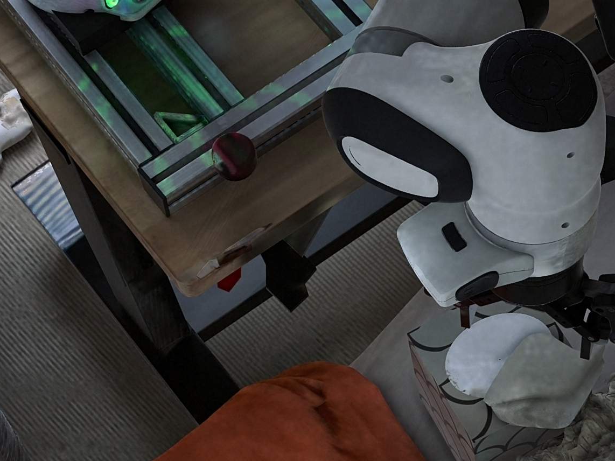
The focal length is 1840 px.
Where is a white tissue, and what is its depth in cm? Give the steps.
Position in the image: (543, 381)
Opposite edges: (521, 425), (564, 344)
Span in pixels = √((564 - 521)² + (425 - 344)²) = 92 px
Actual span ≈ 7.6 cm
Depth = focal length × actual span / span in pixels = 1840 × 7.6 / 92 = 152.0 cm
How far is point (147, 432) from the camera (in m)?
2.382
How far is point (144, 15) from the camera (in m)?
1.676
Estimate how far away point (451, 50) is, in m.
1.111
